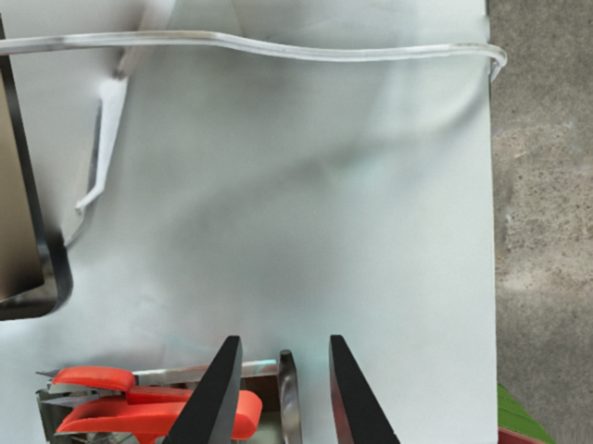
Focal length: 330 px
- Find the depth of the point at (x=145, y=432). I need it in centimeters. Reply in plain English.
- Maybe 16.3 centimetres.
- How far into the scene is the red thread snips seen at (x=139, y=418), counting from the camera? I need it in centimeters. Reply in plain English.
- 16.0 centimetres, roughly.
- the depth at the point at (x=344, y=395)? I need it in centimeters. Reply in plain English.
- Maybe 9.1 centimetres.
- Which of these two is further from the camera: the point at (x=10, y=225), the point at (x=278, y=408)? Reply in plain English.
- The point at (x=278, y=408) is the more distant one.
- Are the camera and the point at (x=264, y=397) separated by more than 40 centimetres? Reply YES or NO.
- NO
- Depth estimate for the point at (x=296, y=389), please. I need it in centimeters. Reply in plain English.
- Roughly 16.8 centimetres from the viewpoint.
- Give the depth of the point at (x=166, y=428) relative to the camera. I need it in centimeters. Reply in plain English.
- Somewhere near 16.1 centimetres.
- How far does the red thread snips seen at (x=139, y=418) sit from the point at (x=344, y=395)? I need it in centimeters. Reply in plain English.
- Close to 12.2 centimetres.
